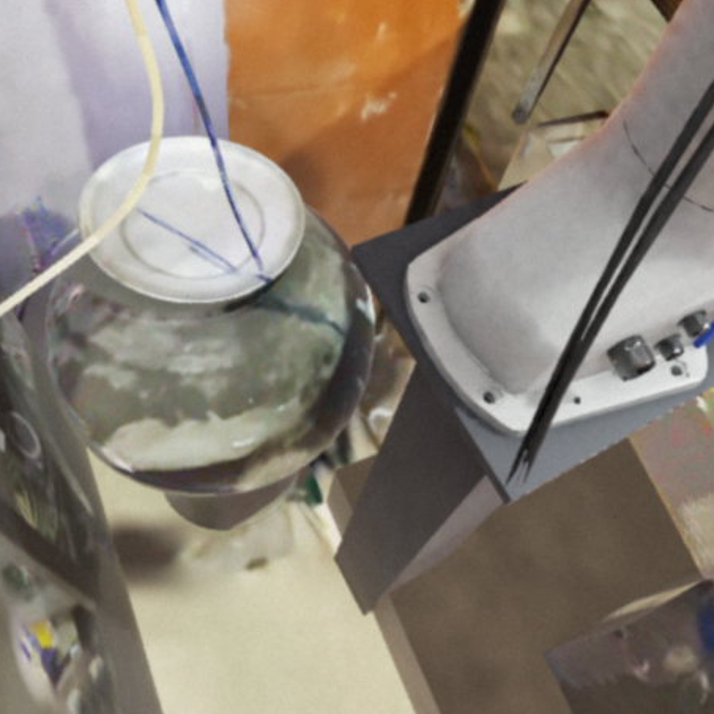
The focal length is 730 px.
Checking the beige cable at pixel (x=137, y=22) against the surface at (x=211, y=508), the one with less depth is the beige cable at pixel (x=137, y=22).
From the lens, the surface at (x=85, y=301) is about 80.1 cm away.
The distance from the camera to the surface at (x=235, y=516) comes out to 125.8 cm.
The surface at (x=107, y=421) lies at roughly 80.5 cm from the camera.
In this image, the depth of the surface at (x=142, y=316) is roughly 77.1 cm.
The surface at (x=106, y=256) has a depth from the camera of 72.8 cm.
